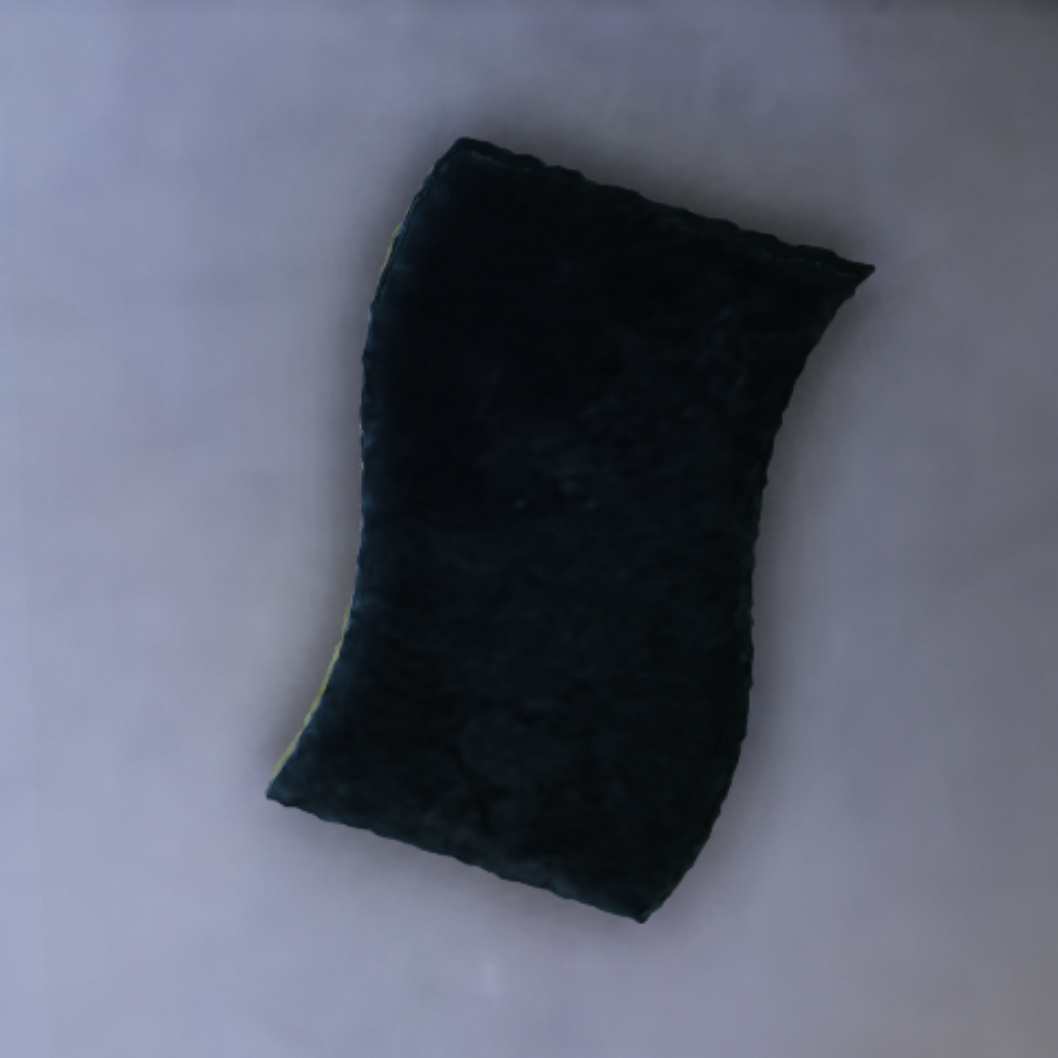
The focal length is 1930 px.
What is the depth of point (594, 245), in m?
0.297
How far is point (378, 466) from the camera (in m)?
0.305
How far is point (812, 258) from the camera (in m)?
0.298
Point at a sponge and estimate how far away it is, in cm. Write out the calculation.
Pixel: (675, 349)
Edges: (463, 863), (647, 198)
Size in the image = sqrt((647 - 463)**2 + (863 - 198)**2) = 690 px
Real size ~ 11.1 cm
Distance = focal length * real size / size in the image = 1930 * 11.1 / 690 = 31.0 cm
